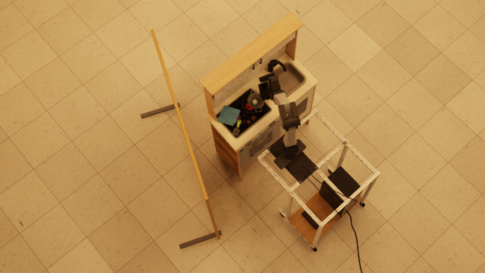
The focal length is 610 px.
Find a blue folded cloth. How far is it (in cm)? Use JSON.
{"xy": [231, 116], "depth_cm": 355.6}
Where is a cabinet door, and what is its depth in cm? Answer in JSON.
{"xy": [302, 103], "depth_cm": 378.5}
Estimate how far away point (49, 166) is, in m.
4.123
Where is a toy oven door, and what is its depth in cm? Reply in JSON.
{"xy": [252, 150], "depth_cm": 377.5}
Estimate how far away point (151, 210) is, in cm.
402.6
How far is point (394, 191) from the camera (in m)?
4.126
